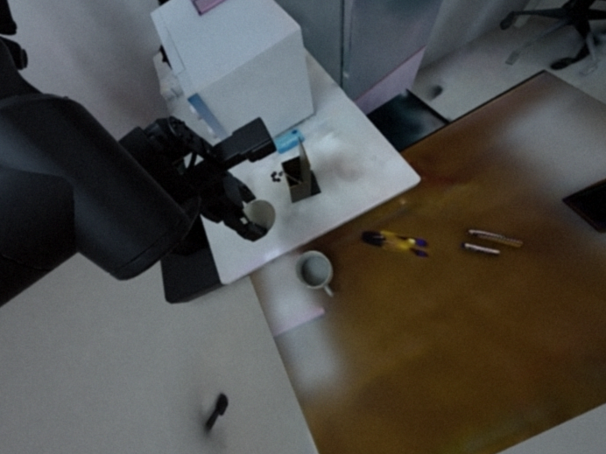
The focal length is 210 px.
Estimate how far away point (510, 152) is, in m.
0.535
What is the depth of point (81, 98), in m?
1.069
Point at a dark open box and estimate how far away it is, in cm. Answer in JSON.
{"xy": [309, 181], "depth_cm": 51.4}
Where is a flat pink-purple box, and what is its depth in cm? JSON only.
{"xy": [203, 3], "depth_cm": 56.6}
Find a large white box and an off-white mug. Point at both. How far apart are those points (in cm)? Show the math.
Large white box: pixel (230, 71), depth: about 46.2 cm
Off-white mug: pixel (308, 263), depth: about 56.2 cm
Offset across the image: about 48.9 cm
Depth offset = 56.2 - 46.2 = 10.0 cm
Total distance = sqrt(offset across the image^2 + depth offset^2) = sqrt(48.9^2 + 10.0^2) = 49.9 cm
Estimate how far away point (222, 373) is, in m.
1.180
